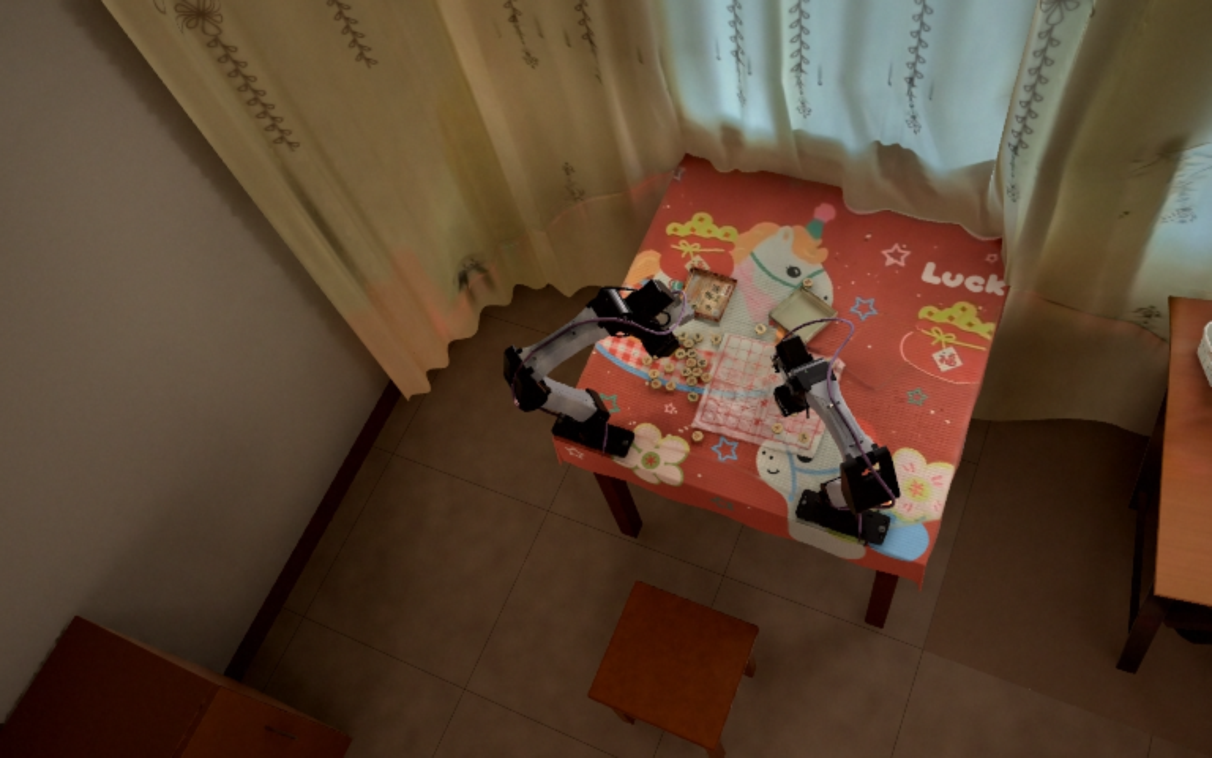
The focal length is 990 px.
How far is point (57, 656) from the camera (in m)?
2.35
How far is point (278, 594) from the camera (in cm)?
316.0
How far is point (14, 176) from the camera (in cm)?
194.0
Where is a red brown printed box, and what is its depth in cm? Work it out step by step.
Pixel: (696, 288)
Edge pixels: (681, 286), (729, 301)
Size in the image = sqrt((729 - 681)^2 + (301 - 286)^2) = 50 px
Real size: about 12.9 cm
Distance from the camera = focal length * real size / size in the image = 990 * 12.9 / 50 = 255.4 cm
